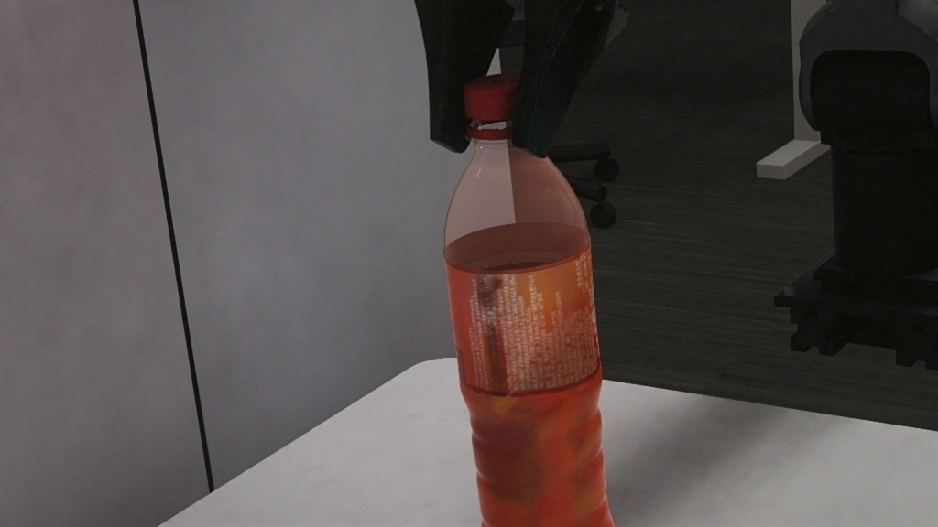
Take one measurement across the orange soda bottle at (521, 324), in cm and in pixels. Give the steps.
Physical size: about 6.0 cm
Opposite edges: (453, 330), (596, 318)
Apparent size = sqrt((596 - 453)^2 + (330 - 318)^2) = 144 px
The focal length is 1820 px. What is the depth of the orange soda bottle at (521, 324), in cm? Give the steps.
Distance from the camera = focal length * physical size / apparent size = 1820 * 6.0 / 144 = 75.8 cm
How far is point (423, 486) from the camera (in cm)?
104.8
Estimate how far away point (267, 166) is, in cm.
113.7
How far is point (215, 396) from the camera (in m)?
1.109
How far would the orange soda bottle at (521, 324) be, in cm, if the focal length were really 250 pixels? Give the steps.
Distance from the camera = focal length * physical size / apparent size = 250 * 6.0 / 144 = 10.4 cm
